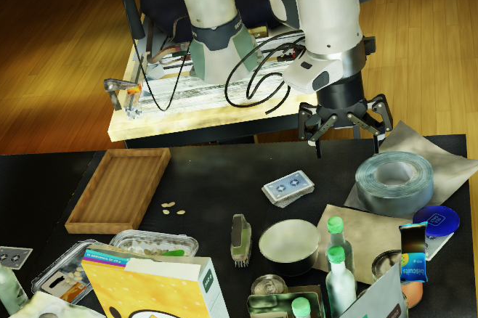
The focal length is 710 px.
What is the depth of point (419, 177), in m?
1.39
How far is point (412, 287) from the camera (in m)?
1.19
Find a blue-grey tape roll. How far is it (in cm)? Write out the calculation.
Position in the image: (384, 165)
Endpoints: (356, 183), (433, 183)
Span in pixels = 433 - 356 = 77 px
True span: about 14.9 cm
Depth = focal length * true span / span in pixels = 710 * 14.9 / 77 = 137.4 cm
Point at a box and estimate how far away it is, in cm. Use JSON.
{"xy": [136, 292], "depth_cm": 102.9}
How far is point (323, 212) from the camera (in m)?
1.43
